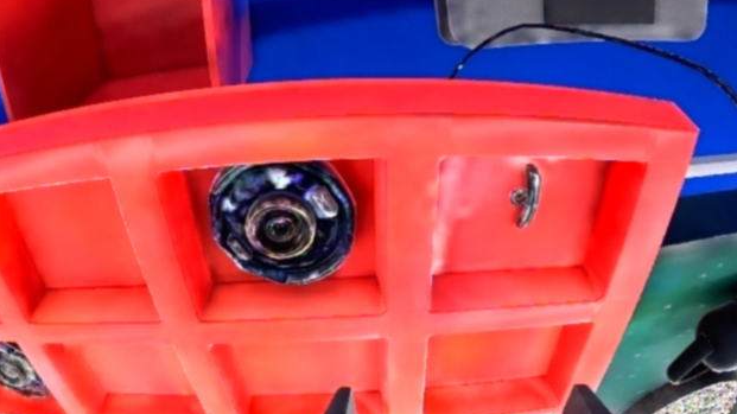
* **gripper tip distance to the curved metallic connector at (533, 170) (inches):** 3.1
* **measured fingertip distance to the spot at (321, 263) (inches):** 2.8
